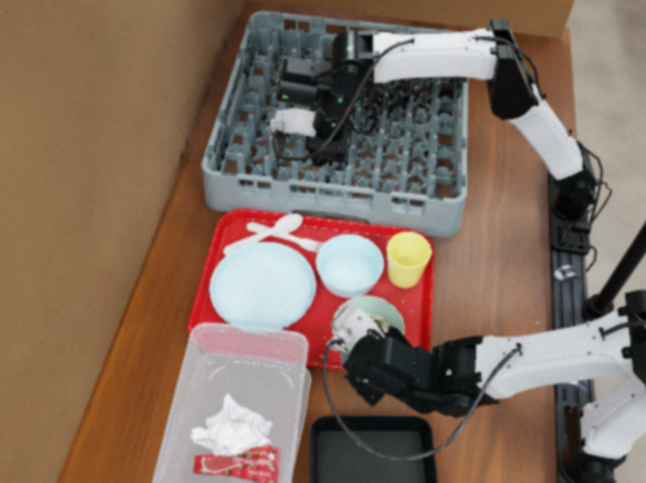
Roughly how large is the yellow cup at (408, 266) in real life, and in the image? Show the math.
Actual size ~ 9.9 cm
Edge pixels: (408, 231), (408, 287)
Apparent size = 287 - 231 = 56 px
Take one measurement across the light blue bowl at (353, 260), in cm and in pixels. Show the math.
Actual size ~ 11.9 cm
Edge pixels: (316, 266), (383, 266)
Apparent size = 383 - 316 = 67 px
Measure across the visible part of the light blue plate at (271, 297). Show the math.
Actual size ~ 18.5 cm
Edge pixels: (211, 278), (315, 290)
Apparent size = sqrt((315 - 211)**2 + (290 - 278)**2) = 105 px
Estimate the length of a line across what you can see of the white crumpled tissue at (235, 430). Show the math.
Actual size ~ 8.1 cm
Edge pixels: (220, 454), (249, 410)
Apparent size = sqrt((249 - 220)**2 + (454 - 410)**2) = 53 px
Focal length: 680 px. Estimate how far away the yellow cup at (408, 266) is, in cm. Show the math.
Depth = focal length * actual size / apparent size = 680 * 9.9 / 56 = 120.2 cm
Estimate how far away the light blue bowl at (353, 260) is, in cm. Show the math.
Depth = focal length * actual size / apparent size = 680 * 11.9 / 67 = 120.8 cm
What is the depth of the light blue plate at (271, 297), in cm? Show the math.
Depth = focal length * actual size / apparent size = 680 * 18.5 / 105 = 119.8 cm
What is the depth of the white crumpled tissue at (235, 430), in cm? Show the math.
Depth = focal length * actual size / apparent size = 680 * 8.1 / 53 = 103.9 cm
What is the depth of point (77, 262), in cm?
98.7
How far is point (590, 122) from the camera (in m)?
2.583
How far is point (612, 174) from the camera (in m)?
2.430
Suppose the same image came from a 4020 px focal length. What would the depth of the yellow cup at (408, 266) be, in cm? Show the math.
Depth = focal length * actual size / apparent size = 4020 * 9.9 / 56 = 710.7 cm
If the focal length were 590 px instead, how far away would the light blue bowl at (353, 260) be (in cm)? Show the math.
Depth = focal length * actual size / apparent size = 590 * 11.9 / 67 = 104.8 cm
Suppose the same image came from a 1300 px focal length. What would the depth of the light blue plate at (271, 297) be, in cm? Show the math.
Depth = focal length * actual size / apparent size = 1300 * 18.5 / 105 = 229.0 cm
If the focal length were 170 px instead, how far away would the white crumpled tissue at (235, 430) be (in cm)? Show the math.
Depth = focal length * actual size / apparent size = 170 * 8.1 / 53 = 26.0 cm
